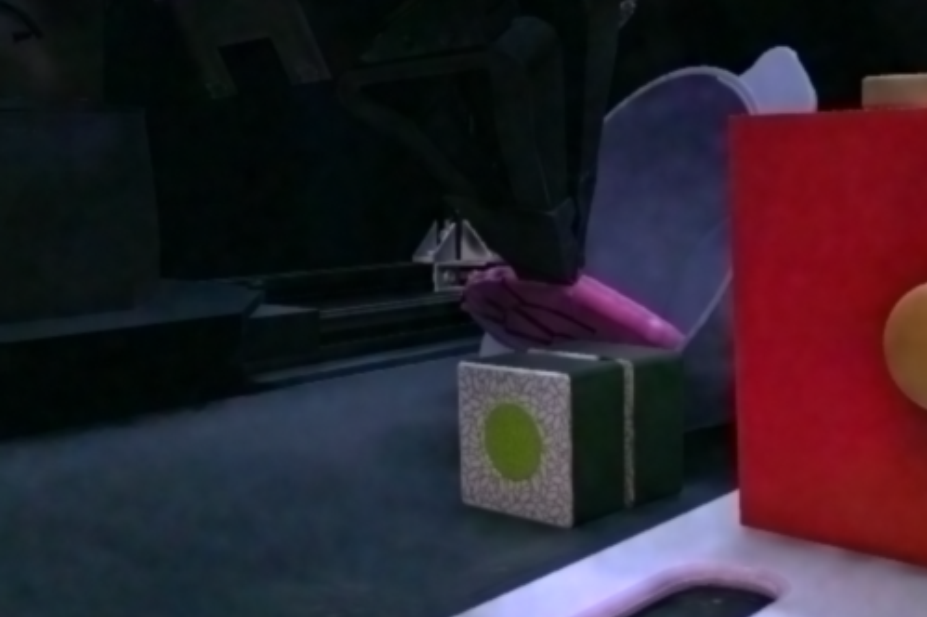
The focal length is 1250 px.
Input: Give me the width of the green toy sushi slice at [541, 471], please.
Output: Something like 4.1 centimetres.
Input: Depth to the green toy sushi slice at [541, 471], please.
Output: Estimated at 29.6 centimetres.
